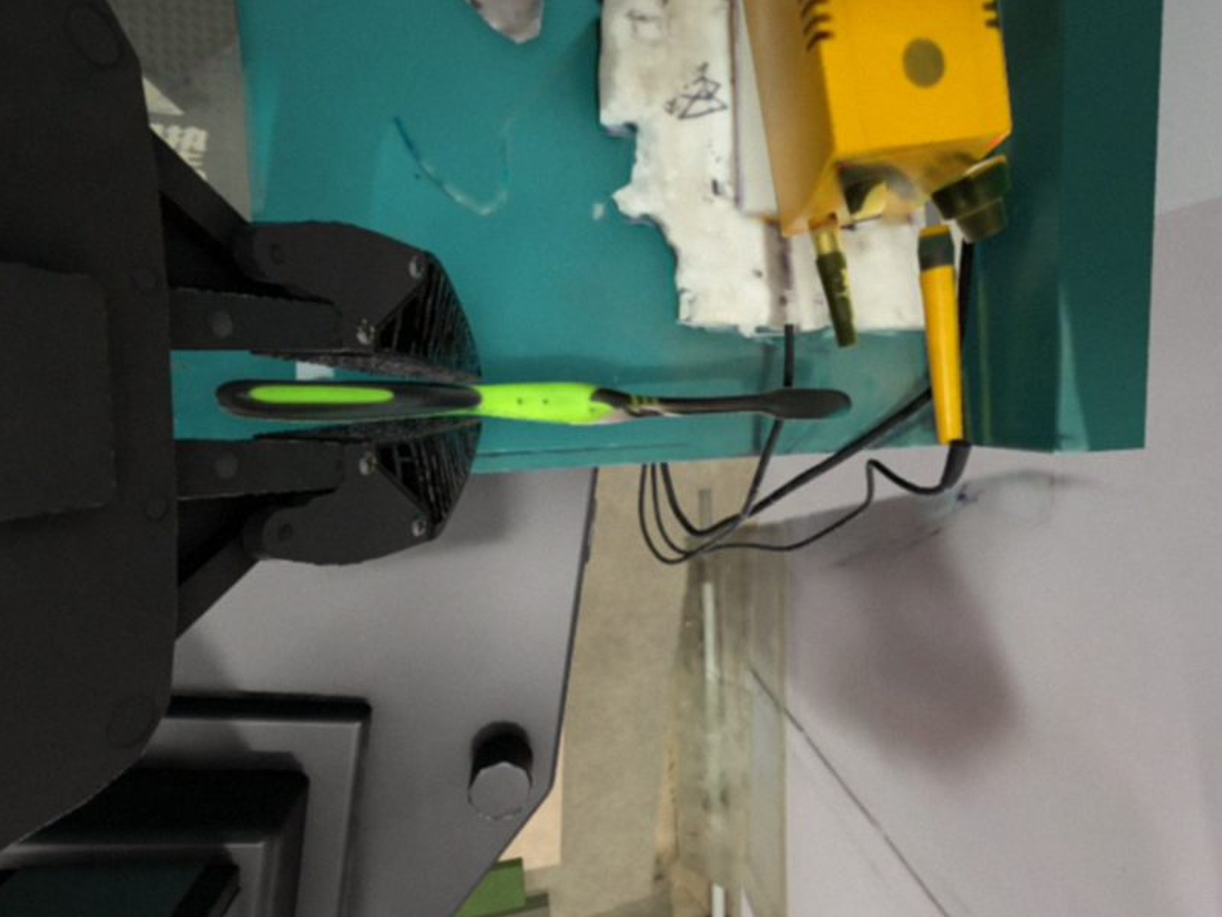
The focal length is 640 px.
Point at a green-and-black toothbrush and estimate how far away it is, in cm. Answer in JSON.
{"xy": [814, 407], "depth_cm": 20.7}
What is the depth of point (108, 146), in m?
0.06
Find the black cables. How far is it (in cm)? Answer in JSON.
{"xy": [766, 455], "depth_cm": 23.1}
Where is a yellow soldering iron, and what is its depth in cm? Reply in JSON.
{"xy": [944, 306], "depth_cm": 22.8}
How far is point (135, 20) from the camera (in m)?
0.18
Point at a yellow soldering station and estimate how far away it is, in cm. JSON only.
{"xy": [891, 132], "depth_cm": 18.0}
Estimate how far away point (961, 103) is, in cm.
18.4
